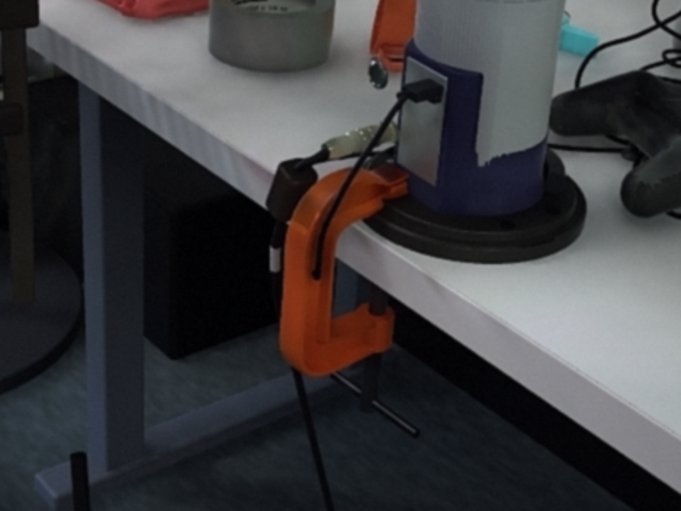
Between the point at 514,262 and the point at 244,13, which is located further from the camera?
the point at 244,13

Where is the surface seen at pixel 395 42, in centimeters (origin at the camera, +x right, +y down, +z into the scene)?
(4.6, -17.6, 111.2)

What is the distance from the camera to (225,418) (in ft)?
6.366

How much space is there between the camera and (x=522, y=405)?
199.1cm

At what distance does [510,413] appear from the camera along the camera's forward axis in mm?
2016

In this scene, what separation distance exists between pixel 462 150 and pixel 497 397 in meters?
1.227

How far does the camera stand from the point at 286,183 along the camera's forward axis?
86.0 centimetres

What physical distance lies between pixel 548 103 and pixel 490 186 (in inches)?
2.53

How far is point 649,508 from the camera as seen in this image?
1.847m

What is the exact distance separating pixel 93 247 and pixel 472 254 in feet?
2.966

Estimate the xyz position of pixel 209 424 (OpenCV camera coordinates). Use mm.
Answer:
(-185, 240, 1926)

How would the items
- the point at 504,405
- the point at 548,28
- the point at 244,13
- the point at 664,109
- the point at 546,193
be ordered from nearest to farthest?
the point at 548,28, the point at 546,193, the point at 664,109, the point at 244,13, the point at 504,405

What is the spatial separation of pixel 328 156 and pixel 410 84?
7.2 centimetres

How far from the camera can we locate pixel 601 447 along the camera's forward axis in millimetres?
1886

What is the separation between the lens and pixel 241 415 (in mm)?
1949

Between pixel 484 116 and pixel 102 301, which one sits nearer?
pixel 484 116

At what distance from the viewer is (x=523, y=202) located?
87.5 cm
